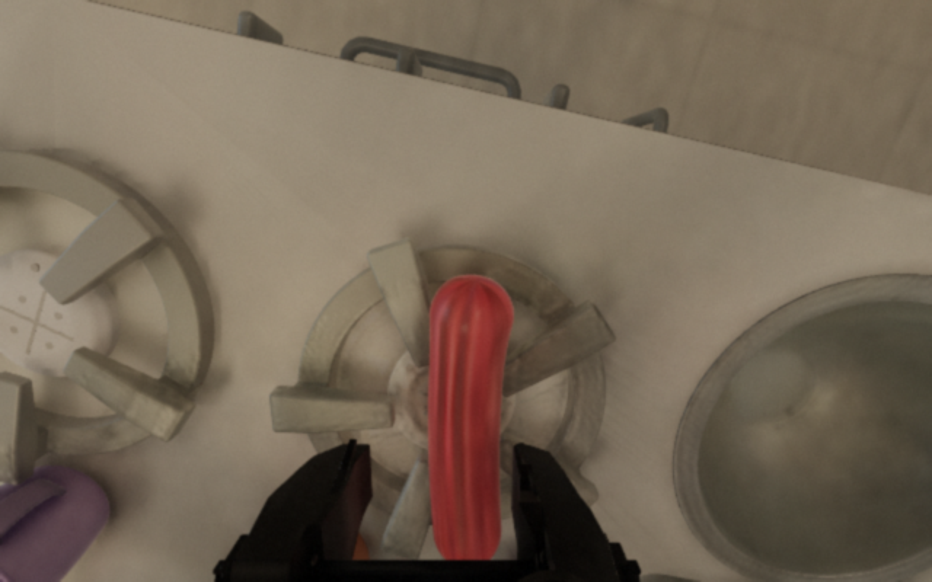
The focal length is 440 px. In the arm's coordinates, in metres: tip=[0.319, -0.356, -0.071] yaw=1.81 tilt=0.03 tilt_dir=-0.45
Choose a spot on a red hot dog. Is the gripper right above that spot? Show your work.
Red hot dog: at (465, 528)
Going straight down, the gripper lands at: (443, 449)
Error right in the image ≈ 0.008 m
Error up in the image ≈ -0.029 m
Image right, in the arm's axes = (cos(yaw), sin(yaw)) = (cos(1.81), sin(1.81)) = (-0.237, 0.972)
Image up, in the arm's axes = (-sin(yaw), cos(yaw)) = (-0.972, -0.237)
Move = error right · image right + error up · image up = 0.008 · (-0.237, 0.972) + (-0.029) · (-0.972, -0.237) = (0.026, 0.015) m
Goal = tip + move = (0.319, -0.356) + (0.026, 0.015) = (0.345, -0.341) m
Distance to move = √(0.026² + 0.015²) = 0.030 m
Lined up (within 0.02 m)? 0.030 ≥ 0.02, so no
